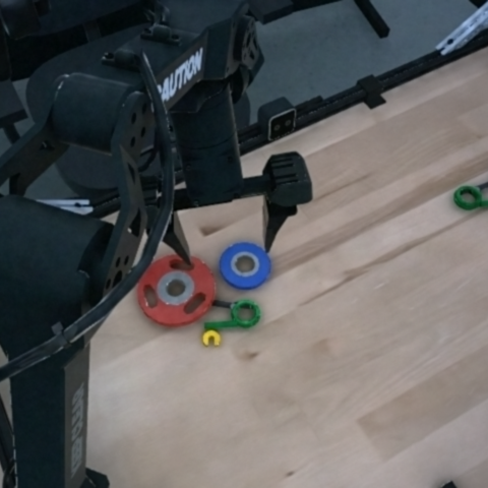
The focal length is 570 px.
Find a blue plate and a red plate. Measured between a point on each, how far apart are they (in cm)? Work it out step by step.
Blue plate: pixel (243, 252), depth ≈ 71.7 cm
Red plate: pixel (167, 311), depth ≈ 67.7 cm
Gap across the image ≈ 11.7 cm
Depth gap = 71.7 - 67.7 = 4.0 cm
Distance = sqrt(gap across the image^2 + depth gap^2) = sqrt(11.7^2 + 4.0^2) = 12.4 cm
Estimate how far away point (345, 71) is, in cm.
201.8
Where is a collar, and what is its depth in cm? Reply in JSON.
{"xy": [245, 303], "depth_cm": 68.0}
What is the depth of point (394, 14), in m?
2.155
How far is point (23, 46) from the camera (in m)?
1.900
